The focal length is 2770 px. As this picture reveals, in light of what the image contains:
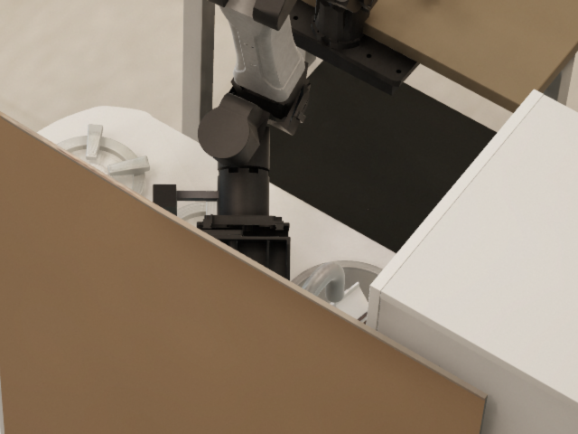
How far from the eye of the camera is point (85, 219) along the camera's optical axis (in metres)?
2.859

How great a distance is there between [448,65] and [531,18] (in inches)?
4.82

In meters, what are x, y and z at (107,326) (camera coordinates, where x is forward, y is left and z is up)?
(2.987, 0.197, -0.118)

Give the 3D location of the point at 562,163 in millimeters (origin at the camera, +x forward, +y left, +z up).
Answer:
(2741, -270, 53)

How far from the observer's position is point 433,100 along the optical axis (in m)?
3.898

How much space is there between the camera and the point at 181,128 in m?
3.713

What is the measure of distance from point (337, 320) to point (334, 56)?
1.795ft

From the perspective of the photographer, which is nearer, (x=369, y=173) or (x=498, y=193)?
(x=498, y=193)

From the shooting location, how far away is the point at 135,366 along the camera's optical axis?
118.46 inches

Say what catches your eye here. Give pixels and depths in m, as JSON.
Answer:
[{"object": "spout", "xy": [335, 277], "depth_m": 2.917}]

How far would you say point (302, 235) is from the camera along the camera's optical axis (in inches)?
123.32

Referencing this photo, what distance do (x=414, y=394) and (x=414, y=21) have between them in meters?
0.593

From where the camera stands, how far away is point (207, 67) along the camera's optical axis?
3.606 meters

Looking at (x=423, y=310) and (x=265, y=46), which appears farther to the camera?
(x=265, y=46)

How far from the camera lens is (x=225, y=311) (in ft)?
9.244

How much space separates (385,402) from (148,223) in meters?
0.299

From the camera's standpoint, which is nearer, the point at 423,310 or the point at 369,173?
the point at 423,310

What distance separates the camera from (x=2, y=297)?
10.117 ft
